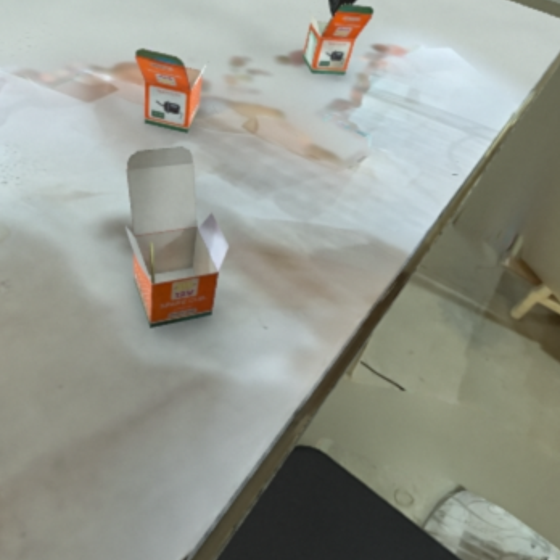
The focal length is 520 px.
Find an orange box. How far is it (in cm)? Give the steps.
Location: (152, 208)
Endpoints: (163, 148), (190, 319)
Apparent span = sqrt((190 - 163)^2 + (319 - 148)^2) = 173 px
Real span: about 12.3 cm
Depth = focal length * real span / apparent span = 520 * 12.3 / 173 = 37.0 cm
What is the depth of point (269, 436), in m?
0.336
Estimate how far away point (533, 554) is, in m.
1.098
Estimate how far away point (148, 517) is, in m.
0.293
